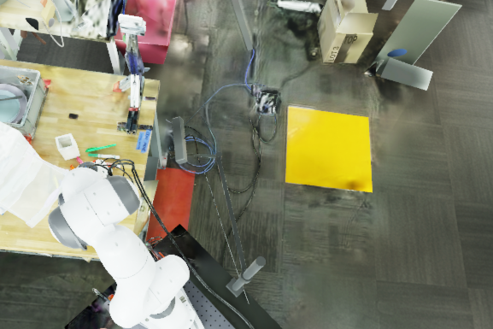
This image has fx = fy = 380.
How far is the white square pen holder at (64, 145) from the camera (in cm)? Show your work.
Actual span ≈ 10.9 cm
Edges: (63, 135), (71, 158)
Span in the image = √((71 - 63)² + (158 - 135)²) = 24 px
Depth = focal length × actual span / span in the image = 380 × 10.9 / 24 = 172.6 cm
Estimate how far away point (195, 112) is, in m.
2.746
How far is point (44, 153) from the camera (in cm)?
170.9
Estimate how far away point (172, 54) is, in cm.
291.3
